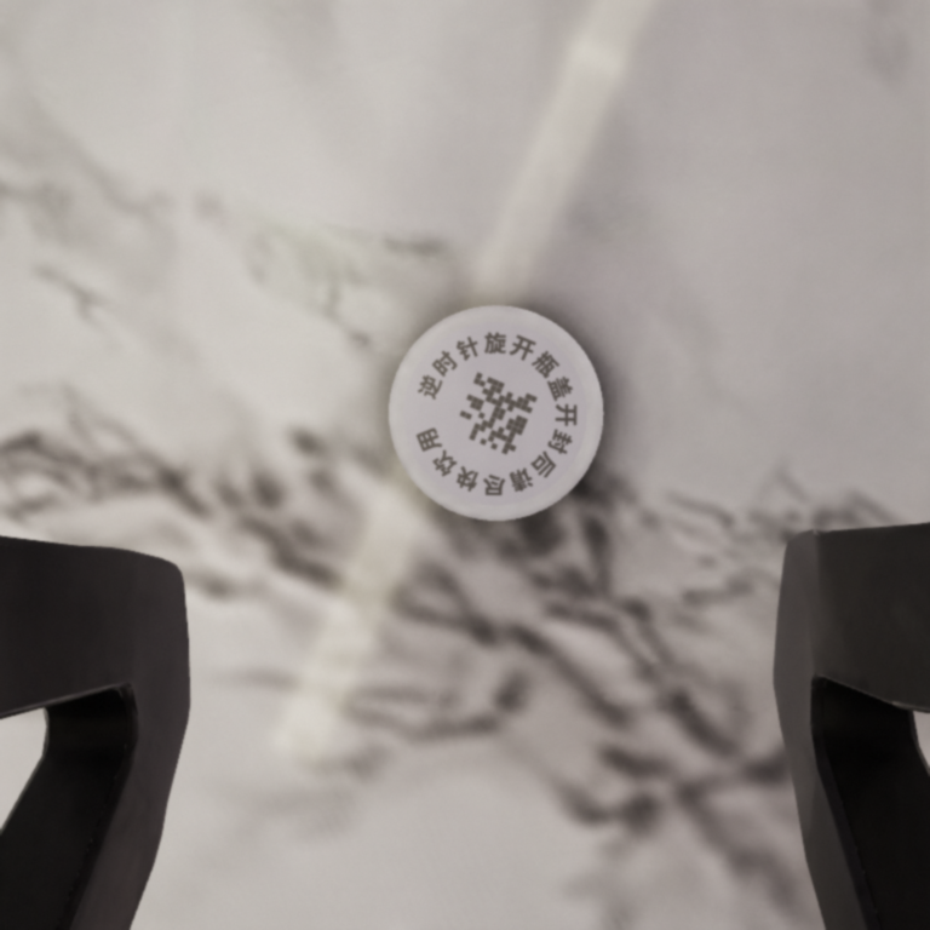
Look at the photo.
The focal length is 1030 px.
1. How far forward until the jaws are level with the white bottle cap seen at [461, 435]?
5.4 cm.
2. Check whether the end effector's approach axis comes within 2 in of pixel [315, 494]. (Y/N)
Y.
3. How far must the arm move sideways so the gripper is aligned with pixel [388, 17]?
Something like 1.0 cm left.
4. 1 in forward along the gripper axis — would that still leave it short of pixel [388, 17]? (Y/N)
Y.
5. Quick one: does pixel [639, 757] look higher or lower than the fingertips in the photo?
Pixel [639, 757] is lower in the photo.
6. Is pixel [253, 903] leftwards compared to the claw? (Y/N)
Y.
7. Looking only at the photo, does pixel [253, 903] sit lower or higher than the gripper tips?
Pixel [253, 903] is lower in the photo.
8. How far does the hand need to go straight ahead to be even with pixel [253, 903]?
Around 5.6 cm forward.
